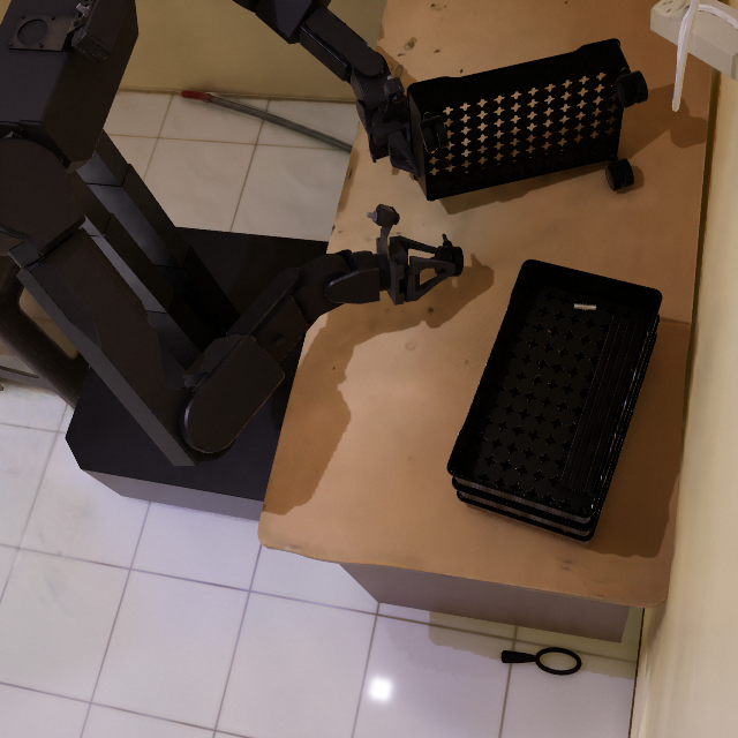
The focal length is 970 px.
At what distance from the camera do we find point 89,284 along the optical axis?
118.9 centimetres

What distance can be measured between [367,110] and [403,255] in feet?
1.01

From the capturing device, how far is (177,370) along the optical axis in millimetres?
2122

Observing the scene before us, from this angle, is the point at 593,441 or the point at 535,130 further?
the point at 535,130

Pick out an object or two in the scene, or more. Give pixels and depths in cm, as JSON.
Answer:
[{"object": "black caster wheel", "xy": [450, 250], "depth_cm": 144.8}, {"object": "black plastic crate", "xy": [578, 62], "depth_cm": 142.0}, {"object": "grey broom pole", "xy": [186, 95], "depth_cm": 273.2}, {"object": "black magnifying glass", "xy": [506, 659], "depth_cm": 197.3}]

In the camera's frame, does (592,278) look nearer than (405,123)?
Yes

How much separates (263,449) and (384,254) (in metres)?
0.71

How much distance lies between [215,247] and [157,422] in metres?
1.05

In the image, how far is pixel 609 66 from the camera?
141.2cm

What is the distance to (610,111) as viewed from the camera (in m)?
1.48

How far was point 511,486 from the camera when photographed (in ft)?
4.37

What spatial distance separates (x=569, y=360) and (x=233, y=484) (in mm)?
894

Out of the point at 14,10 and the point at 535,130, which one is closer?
the point at 14,10

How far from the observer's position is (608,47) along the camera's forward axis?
1.43m

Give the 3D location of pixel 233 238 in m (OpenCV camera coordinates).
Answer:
(-0.311, -0.300, 2.233)

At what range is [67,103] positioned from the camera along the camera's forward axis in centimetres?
117.9

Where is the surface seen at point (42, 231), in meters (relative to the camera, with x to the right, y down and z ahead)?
(-0.383, -0.161, 1.139)

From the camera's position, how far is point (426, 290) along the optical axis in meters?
1.44
